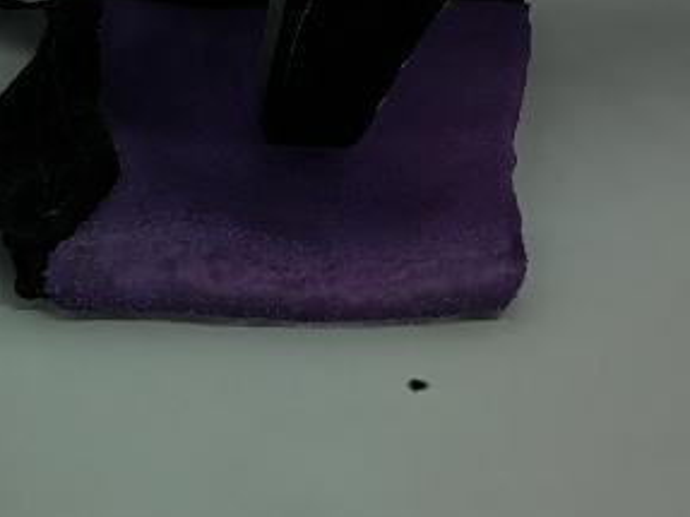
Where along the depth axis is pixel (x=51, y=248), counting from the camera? Roughly 85.3 centimetres.
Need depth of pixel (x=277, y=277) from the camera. Somewhere near 85.3 centimetres.
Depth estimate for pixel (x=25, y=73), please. Roughly 91.6 centimetres.
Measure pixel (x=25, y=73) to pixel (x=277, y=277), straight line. About 9.5 centimetres apart.
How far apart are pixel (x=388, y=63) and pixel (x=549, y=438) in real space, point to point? ~8.8 centimetres
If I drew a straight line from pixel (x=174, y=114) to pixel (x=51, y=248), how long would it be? Close to 5.3 centimetres.
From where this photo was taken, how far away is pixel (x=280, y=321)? Roughly 85.9 centimetres.
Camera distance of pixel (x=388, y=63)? I'd say 86.2 centimetres.
